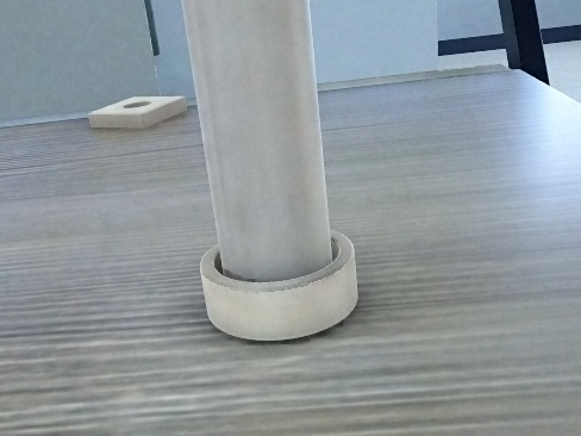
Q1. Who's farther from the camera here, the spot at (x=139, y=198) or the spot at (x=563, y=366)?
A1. Between the spot at (x=139, y=198) and the spot at (x=563, y=366), the object deeper in the scene is the spot at (x=139, y=198).

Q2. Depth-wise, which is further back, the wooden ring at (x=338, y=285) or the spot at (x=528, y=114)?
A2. Ranking the wooden ring at (x=338, y=285) and the spot at (x=528, y=114) by depth, the farther comes out as the spot at (x=528, y=114).

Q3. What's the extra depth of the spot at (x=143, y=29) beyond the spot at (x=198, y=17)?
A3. From the viewpoint, the spot at (x=143, y=29) is farther than the spot at (x=198, y=17) by approximately 123.8 centimetres.

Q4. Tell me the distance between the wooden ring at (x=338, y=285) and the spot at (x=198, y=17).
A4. The straight-line distance between the wooden ring at (x=338, y=285) and the spot at (x=198, y=17) is 7.2 centimetres.

